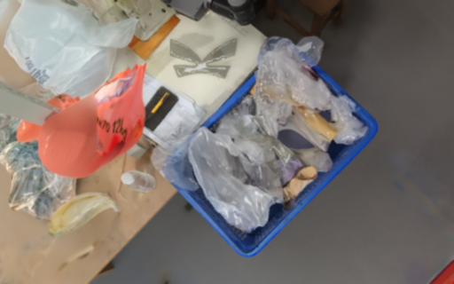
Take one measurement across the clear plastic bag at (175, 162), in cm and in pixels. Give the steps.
Physical span ≈ 11.5 cm
Edges: (153, 164), (189, 161)
Span in the image = √((189 − 153)² + (164 − 161)²) = 36 px
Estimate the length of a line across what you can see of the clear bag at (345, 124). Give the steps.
Physical span ≈ 16.2 cm
Edges: (331, 96), (355, 141)
Span in the image = √((355 − 331)² + (141 − 96)²) = 51 px
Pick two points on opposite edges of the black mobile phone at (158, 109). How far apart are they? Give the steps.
Physical span ≈ 7.9 cm
Edges: (148, 102), (166, 115)
Span in the image = √((166 − 148)² + (115 − 102)²) = 22 px
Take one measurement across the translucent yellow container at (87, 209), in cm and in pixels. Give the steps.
Physical span ≈ 20.9 cm
Edges: (47, 225), (110, 197)
Span in the image = √((110 − 47)² + (225 − 197)²) = 69 px
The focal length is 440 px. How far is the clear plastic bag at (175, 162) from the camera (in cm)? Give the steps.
Depth = focal length × physical span ÷ span in the image = 440 × 11.5 ÷ 36 = 140.6 cm
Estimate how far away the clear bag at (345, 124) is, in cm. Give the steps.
Depth = focal length × physical span ÷ span in the image = 440 × 16.2 ÷ 51 = 139.8 cm
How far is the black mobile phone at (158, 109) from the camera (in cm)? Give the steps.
Depth = focal length × physical span ÷ span in the image = 440 × 7.9 ÷ 22 = 158.0 cm
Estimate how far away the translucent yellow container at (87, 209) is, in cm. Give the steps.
Depth = focal length × physical span ÷ span in the image = 440 × 20.9 ÷ 69 = 133.3 cm
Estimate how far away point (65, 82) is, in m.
1.473
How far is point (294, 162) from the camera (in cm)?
143.3
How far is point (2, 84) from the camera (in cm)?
72.2
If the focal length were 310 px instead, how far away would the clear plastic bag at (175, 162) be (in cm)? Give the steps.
Depth = focal length × physical span ÷ span in the image = 310 × 11.5 ÷ 36 = 99.0 cm
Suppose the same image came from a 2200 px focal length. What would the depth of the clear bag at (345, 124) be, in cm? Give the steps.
Depth = focal length × physical span ÷ span in the image = 2200 × 16.2 ÷ 51 = 698.8 cm
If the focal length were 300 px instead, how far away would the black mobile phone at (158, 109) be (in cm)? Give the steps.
Depth = focal length × physical span ÷ span in the image = 300 × 7.9 ÷ 22 = 107.7 cm
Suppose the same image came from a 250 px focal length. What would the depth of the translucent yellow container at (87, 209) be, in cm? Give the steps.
Depth = focal length × physical span ÷ span in the image = 250 × 20.9 ÷ 69 = 75.7 cm
